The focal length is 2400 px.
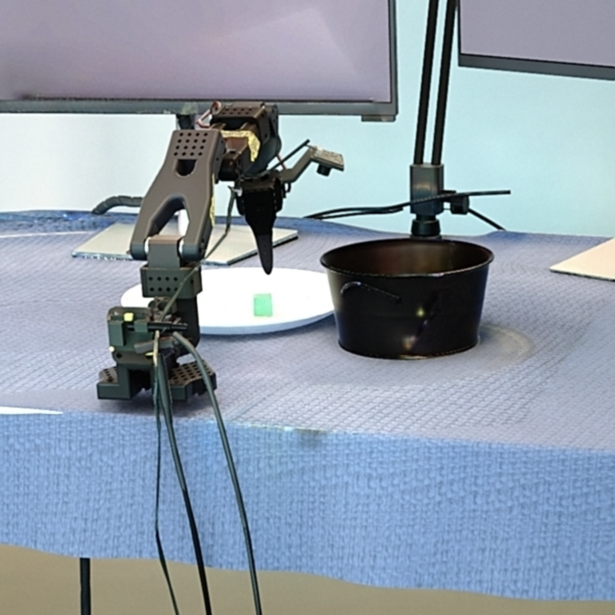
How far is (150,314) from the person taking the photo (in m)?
2.108

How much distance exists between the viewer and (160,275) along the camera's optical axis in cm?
219.0

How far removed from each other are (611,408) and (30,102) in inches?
37.44

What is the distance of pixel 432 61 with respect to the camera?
2.817 m

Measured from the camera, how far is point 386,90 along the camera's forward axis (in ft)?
8.817

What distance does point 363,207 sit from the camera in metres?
2.850

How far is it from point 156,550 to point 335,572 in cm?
17.3

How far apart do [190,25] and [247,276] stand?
316mm

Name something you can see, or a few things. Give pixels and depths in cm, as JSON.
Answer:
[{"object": "green cube", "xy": [262, 304], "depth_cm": 246.8}, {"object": "black pot", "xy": [422, 284], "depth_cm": 227.2}]

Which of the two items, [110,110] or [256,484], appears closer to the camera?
[256,484]

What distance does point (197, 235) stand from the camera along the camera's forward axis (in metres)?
2.183

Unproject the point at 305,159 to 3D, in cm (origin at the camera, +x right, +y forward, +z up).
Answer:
(-0.2, 240.9, 14.8)

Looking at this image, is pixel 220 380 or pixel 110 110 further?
pixel 110 110

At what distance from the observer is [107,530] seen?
216.8 cm

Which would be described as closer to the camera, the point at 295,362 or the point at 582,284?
the point at 295,362

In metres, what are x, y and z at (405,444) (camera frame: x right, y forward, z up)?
(0.084, 2.061, -0.118)

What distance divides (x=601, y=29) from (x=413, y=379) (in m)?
0.557

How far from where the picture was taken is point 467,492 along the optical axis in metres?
2.048
